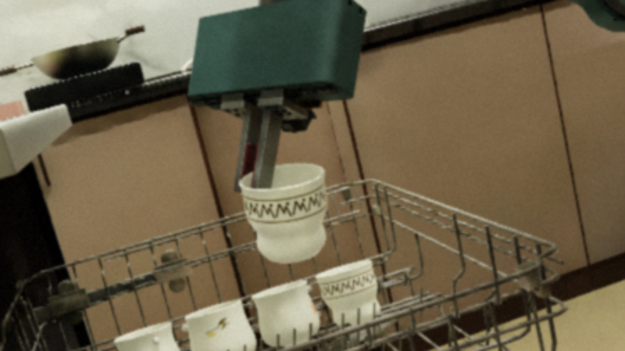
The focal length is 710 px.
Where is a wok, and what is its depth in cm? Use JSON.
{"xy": [103, 54], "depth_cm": 194.0}
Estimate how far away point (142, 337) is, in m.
0.76
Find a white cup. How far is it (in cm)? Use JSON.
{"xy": [300, 187], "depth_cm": 52.9}
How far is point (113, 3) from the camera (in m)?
2.16
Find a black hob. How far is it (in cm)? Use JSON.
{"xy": [95, 88], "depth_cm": 180.6}
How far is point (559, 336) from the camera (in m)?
1.72
